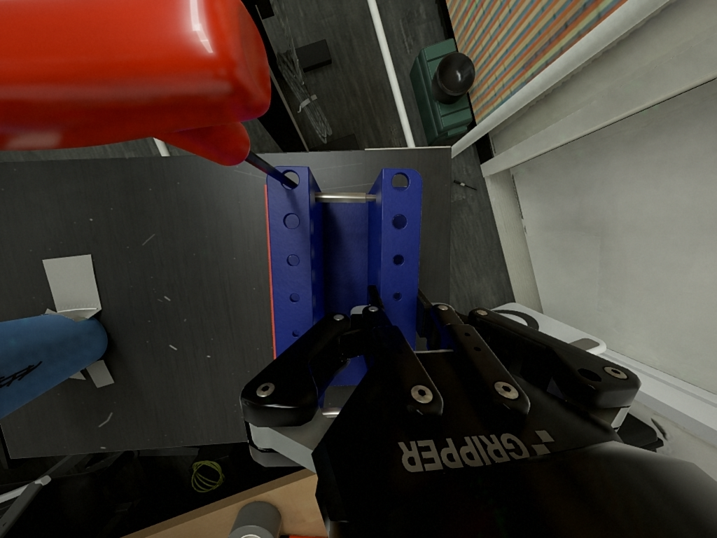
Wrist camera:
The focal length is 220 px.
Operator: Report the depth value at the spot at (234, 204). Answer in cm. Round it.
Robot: It's roughly 22 cm from the lens.
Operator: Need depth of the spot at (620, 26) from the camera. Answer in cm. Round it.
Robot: Looks like 32 cm.
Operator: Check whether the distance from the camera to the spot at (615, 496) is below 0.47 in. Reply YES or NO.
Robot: NO
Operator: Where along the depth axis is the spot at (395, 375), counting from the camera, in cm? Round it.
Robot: 7 cm from the camera.
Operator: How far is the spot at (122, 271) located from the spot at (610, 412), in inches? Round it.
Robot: About 14 in apart.
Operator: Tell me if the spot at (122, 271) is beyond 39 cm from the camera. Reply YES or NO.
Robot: NO
